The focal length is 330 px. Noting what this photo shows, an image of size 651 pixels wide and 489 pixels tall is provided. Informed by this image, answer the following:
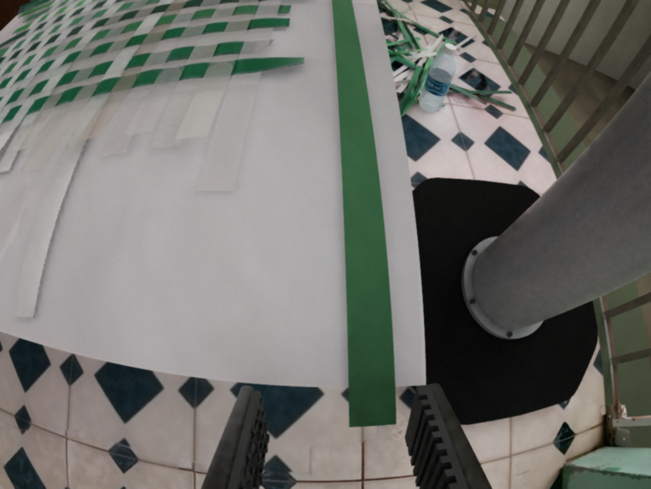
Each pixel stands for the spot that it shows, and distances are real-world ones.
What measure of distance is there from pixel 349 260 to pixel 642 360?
1009 mm

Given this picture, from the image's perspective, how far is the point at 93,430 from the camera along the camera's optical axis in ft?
1.529

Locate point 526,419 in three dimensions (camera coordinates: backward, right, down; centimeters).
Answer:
(-51.6, 41.0, 35.7)

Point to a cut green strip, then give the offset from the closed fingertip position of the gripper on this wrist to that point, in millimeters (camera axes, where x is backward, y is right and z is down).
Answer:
(409, 93), offset (-739, 231, -472)

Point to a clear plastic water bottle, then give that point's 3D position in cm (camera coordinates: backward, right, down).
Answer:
(437, 70), at (-70.5, 27.9, -43.1)

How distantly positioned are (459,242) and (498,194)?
6.96 inches

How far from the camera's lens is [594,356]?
0.567m

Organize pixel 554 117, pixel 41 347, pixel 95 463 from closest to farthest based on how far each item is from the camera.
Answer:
pixel 95 463 < pixel 41 347 < pixel 554 117

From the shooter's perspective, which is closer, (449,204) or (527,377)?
(527,377)

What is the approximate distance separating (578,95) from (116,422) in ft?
7.293

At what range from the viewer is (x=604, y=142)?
0.249 m

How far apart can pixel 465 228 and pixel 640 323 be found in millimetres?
655

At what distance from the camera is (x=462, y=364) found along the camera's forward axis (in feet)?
1.701

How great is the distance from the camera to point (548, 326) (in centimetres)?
54.9

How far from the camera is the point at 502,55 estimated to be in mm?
1019

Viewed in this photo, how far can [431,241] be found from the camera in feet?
2.019

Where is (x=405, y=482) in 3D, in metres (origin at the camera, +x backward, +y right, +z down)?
(-0.470, 0.144, 0.430)

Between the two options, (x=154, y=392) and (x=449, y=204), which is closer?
(x=154, y=392)

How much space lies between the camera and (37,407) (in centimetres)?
46.3
